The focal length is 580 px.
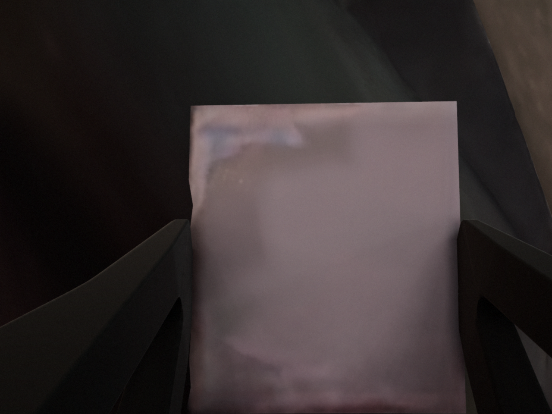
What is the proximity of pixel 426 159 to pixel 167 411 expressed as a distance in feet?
0.206

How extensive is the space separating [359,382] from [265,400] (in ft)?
0.057

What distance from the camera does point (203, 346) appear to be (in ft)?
0.348

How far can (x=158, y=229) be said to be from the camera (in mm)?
190

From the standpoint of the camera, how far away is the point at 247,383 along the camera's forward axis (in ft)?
0.345

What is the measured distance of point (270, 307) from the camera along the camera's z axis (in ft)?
0.349

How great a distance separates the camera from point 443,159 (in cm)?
10.7

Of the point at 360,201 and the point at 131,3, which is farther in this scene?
the point at 131,3

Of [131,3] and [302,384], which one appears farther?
[131,3]

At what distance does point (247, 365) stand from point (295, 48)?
0.479 feet

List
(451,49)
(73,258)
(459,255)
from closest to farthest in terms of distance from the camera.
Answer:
(459,255), (73,258), (451,49)

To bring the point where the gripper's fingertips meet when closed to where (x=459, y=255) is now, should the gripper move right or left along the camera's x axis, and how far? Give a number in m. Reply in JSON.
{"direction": "right", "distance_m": 0.024}

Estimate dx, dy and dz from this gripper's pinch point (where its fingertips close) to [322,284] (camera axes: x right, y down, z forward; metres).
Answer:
(0.000, 0.007, -0.001)

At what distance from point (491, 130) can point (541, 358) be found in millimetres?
104

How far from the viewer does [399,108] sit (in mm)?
108

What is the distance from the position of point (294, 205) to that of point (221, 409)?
0.129ft

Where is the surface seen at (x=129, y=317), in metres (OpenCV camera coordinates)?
(-0.017, 0.013, 0.066)

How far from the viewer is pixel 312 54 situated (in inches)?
8.83

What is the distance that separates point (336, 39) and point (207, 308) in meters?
0.162

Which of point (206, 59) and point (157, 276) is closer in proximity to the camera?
point (157, 276)

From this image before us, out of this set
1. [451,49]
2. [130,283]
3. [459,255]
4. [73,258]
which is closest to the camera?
[130,283]

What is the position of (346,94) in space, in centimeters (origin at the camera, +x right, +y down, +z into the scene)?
(2.8, -4.4, 22.6)

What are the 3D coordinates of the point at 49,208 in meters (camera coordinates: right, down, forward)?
(-0.078, 0.000, 0.199)

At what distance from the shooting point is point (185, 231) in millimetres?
99

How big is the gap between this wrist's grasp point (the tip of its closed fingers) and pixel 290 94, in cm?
11.4

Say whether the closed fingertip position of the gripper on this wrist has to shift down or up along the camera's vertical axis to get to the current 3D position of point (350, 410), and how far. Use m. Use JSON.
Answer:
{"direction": "down", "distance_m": 0.029}

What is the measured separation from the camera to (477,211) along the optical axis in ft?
0.809
